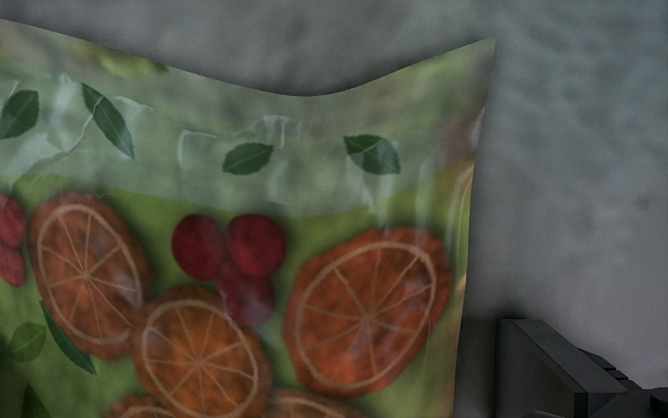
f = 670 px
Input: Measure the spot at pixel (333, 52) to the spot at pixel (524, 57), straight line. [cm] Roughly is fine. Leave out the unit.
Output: 3
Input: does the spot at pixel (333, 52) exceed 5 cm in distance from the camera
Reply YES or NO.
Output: YES
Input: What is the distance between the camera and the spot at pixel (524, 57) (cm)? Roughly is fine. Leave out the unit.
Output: 11
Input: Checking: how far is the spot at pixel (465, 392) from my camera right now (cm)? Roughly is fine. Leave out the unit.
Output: 11
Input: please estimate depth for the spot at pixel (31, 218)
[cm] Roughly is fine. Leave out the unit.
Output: 10
